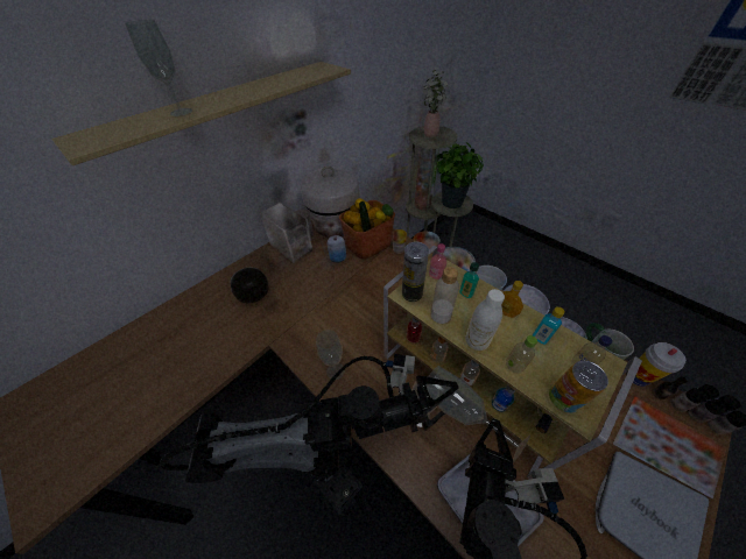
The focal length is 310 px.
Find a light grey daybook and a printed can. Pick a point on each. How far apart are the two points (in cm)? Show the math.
Light grey daybook: pixel (632, 511), depth ≈ 74.1 cm
Printed can: pixel (574, 381), depth ≈ 52.5 cm
Difference across the image ≈ 47.5 cm
Depth difference = 74.1 - 52.5 = 21.6 cm
Total distance = sqrt(difference across the image^2 + depth difference^2) = sqrt(47.5^2 + 21.6^2) = 52.2 cm
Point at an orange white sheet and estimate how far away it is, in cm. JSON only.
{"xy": [674, 450], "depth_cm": 83.6}
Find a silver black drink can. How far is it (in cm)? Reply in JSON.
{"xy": [413, 284], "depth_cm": 71.5}
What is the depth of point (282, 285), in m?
1.276
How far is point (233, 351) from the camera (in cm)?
108.0
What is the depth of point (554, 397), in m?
0.584
